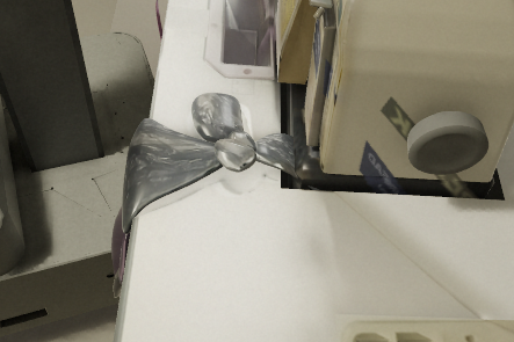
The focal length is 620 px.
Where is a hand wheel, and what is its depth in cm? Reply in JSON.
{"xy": [442, 135], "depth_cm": 46.7}
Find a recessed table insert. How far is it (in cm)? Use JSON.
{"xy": [233, 8], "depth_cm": 68.8}
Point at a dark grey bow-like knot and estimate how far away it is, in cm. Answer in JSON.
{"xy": [147, 181], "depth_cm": 52.2}
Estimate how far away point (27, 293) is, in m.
0.985
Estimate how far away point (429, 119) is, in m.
0.474
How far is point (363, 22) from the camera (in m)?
0.447
